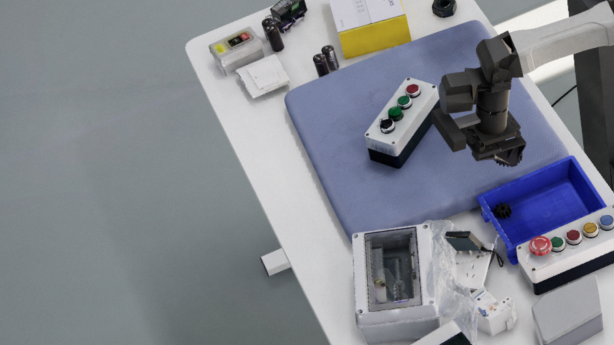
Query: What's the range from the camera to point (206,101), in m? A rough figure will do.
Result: 4.6
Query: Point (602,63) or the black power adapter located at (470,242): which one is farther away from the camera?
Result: point (602,63)
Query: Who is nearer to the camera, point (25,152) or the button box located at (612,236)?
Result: button box located at (612,236)
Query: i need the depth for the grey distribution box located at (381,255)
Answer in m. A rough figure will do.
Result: 3.1
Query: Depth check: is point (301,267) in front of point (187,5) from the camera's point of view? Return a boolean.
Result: true
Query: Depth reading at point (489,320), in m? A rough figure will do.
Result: 3.0
